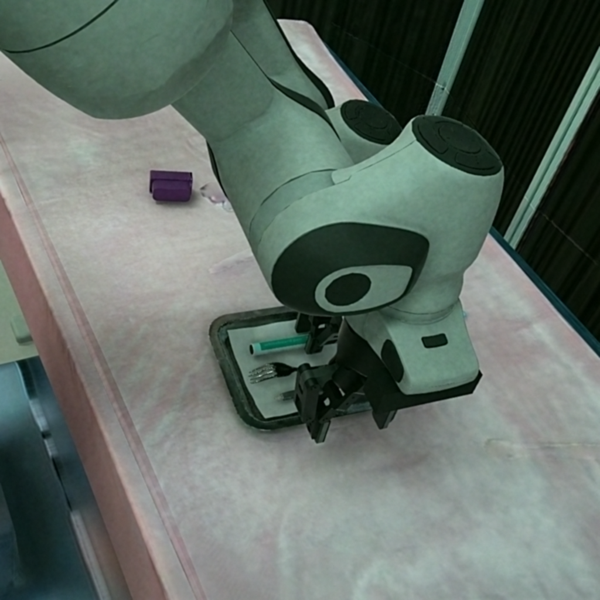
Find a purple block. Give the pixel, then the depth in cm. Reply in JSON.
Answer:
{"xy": [177, 190], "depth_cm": 120.7}

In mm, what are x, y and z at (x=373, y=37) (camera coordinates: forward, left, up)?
(1850, -168, 598)

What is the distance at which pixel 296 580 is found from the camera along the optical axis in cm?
84.9

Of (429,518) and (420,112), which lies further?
(420,112)

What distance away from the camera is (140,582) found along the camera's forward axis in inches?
36.76

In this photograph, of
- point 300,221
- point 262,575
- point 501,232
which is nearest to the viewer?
point 300,221

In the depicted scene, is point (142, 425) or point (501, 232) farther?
point (501, 232)

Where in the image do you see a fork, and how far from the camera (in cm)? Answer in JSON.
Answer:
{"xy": [278, 367], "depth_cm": 101.5}

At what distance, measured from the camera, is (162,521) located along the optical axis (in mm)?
875

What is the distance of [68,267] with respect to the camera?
109.6 centimetres

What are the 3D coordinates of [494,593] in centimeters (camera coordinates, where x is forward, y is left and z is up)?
(88.0, -21.1, -31.8)

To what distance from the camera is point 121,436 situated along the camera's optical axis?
0.942 metres

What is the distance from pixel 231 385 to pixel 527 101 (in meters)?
0.982

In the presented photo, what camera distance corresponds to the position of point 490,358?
3.686ft

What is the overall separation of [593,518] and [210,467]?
0.461m

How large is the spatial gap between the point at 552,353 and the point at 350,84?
0.677 m

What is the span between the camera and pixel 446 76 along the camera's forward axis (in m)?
1.954

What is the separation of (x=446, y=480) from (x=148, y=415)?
363mm

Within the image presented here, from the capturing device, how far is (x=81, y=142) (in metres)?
1.285
